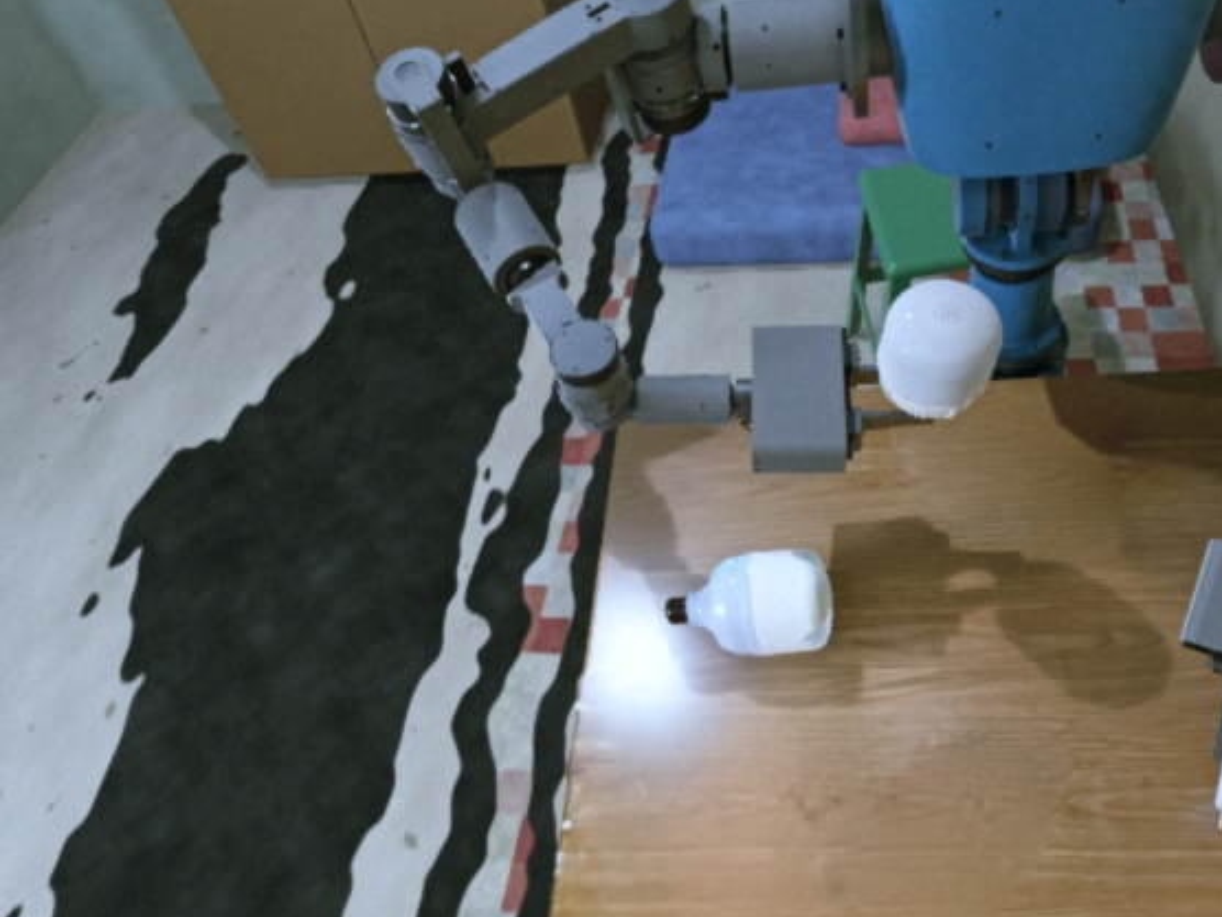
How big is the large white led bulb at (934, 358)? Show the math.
Actual size ≈ 11.9 cm
Edge pixels: (915, 417), (960, 281)
Size in the image = √((960 − 915)² + (417 − 281)²) = 143 px
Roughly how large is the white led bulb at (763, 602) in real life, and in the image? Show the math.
Actual size ≈ 15.9 cm
Edge pixels: (664, 610), (832, 598)
Size in the image = √((832 − 664)² + (610 − 598)²) = 168 px
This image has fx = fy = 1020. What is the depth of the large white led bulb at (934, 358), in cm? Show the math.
Depth = focal length × actual size / size in the image = 1020 × 11.9 / 143 = 84.9 cm
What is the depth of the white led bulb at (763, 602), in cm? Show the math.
Depth = focal length × actual size / size in the image = 1020 × 15.9 / 168 = 96.5 cm
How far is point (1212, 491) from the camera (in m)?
1.012
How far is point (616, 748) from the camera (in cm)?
93.5
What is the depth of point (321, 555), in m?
2.133
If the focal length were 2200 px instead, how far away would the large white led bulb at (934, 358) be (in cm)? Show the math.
Depth = focal length × actual size / size in the image = 2200 × 11.9 / 143 = 183.1 cm
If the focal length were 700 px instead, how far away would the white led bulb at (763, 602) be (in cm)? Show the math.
Depth = focal length × actual size / size in the image = 700 × 15.9 / 168 = 66.2 cm
